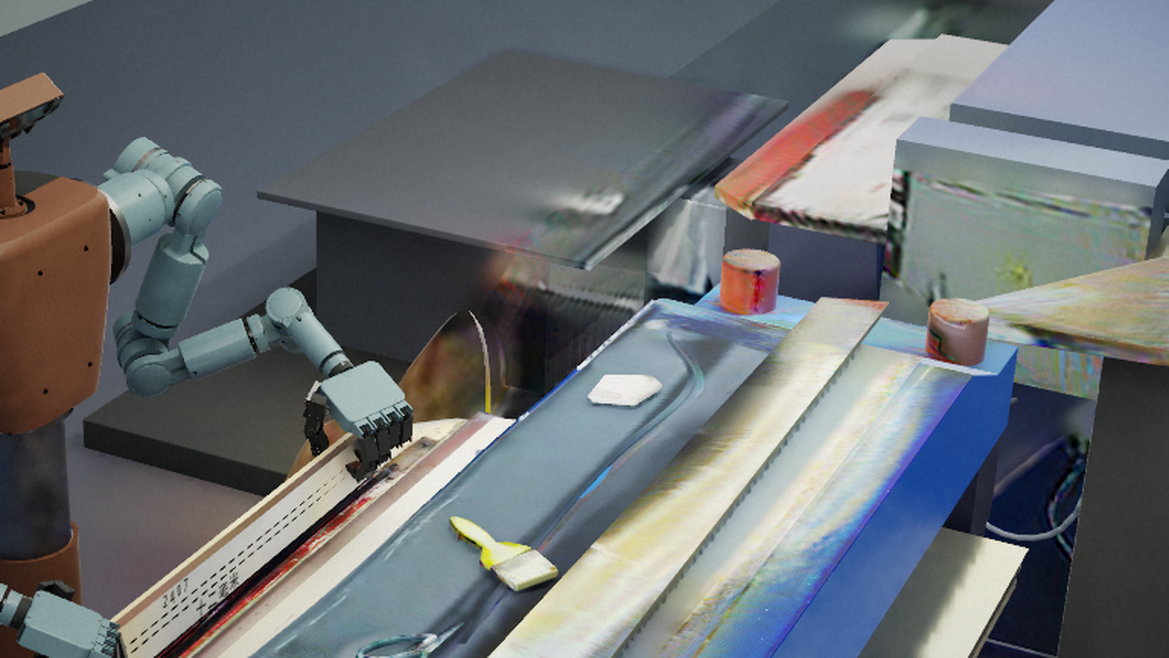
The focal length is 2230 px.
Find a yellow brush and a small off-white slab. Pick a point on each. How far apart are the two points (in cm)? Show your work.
Yellow brush: at (533, 571), depth ~ 259.8 cm
Small off-white slab: at (614, 390), depth ~ 305.9 cm
Offset across the image ~ 22.2 cm
Depth offset = 305.9 - 259.8 = 46.1 cm
Total distance = sqrt(offset across the image**2 + depth offset**2) = sqrt(22.2**2 + 46.1**2) = 51.2 cm
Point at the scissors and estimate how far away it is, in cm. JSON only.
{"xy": [433, 640], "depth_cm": 247.0}
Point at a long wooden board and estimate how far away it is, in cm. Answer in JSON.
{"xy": [595, 602], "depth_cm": 254.4}
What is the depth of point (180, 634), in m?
3.042
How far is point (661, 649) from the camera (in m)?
2.486
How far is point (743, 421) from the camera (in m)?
2.982
